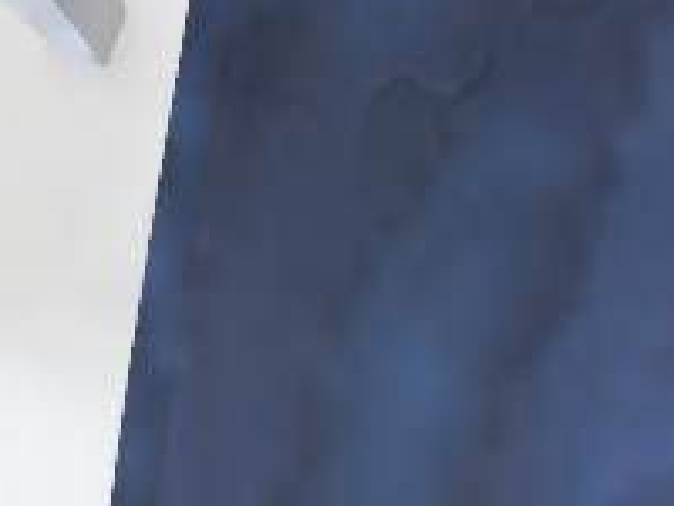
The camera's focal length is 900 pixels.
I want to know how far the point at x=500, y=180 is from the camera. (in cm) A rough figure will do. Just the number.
21
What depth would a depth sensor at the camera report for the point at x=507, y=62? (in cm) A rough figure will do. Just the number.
21
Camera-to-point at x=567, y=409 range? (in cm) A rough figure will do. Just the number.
21
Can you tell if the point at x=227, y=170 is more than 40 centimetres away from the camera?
No.
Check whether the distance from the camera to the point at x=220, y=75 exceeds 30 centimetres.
No.
